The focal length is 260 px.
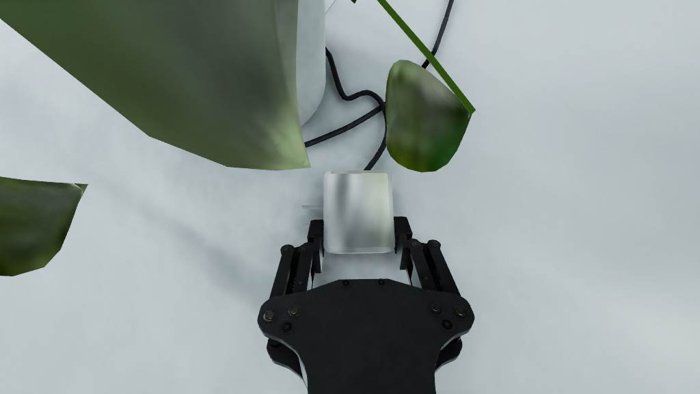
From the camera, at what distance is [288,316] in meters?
0.109

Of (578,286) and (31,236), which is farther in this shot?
(578,286)

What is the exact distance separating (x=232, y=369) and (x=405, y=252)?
0.144m

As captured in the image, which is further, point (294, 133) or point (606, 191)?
point (606, 191)

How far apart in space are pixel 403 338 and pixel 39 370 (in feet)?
0.829

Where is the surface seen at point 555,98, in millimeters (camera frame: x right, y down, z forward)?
(174, -84, 224)

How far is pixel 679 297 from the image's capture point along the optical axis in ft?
0.614

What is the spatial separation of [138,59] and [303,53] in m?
0.147

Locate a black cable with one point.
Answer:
[373,94]

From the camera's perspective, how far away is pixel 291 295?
118 millimetres

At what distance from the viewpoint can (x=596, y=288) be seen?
0.620 feet

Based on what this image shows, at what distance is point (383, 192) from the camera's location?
17.2 centimetres

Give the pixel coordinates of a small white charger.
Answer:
[347, 214]

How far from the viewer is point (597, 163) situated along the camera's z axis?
211 mm

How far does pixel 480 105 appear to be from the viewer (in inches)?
8.79

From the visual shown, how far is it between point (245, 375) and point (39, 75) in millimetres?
311

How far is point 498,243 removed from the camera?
0.197 m

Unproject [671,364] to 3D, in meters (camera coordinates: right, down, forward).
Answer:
(0.216, 0.112, 0.178)

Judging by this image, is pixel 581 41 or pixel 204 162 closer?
pixel 204 162
